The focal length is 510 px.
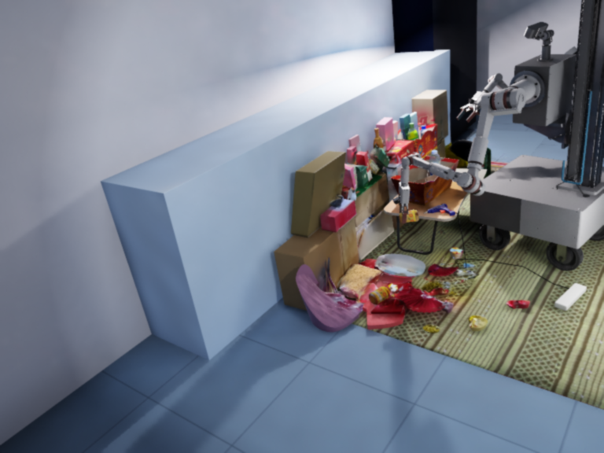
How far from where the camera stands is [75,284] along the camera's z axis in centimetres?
221.0

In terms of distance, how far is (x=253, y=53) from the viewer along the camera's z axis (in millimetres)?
2846

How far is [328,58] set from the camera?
3415 millimetres

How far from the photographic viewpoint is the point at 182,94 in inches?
98.55

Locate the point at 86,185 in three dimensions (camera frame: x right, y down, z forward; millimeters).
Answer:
(-921, -173, 2177)

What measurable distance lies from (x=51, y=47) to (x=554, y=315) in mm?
2378

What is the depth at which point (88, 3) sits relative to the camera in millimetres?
2056

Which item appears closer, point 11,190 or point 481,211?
point 11,190

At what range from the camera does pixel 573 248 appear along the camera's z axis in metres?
2.45

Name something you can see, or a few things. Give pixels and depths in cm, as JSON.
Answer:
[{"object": "red packaging", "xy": [390, 307], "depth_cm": 240.9}, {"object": "olive-brown carton", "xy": [319, 195], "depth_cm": 253.8}, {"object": "white power strip", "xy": [568, 297], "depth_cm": 231.8}, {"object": "white disc", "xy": [399, 261], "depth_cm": 280.9}]

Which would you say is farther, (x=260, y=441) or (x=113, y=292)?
(x=113, y=292)

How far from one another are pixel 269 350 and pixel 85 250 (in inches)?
36.63

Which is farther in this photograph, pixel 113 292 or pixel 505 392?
pixel 113 292

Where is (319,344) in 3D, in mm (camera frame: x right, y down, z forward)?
(81, 539, 2333)

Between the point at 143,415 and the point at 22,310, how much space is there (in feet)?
2.12

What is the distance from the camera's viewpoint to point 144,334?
2.55 meters

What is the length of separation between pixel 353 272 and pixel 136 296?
110.6cm

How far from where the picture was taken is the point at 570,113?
2.34m
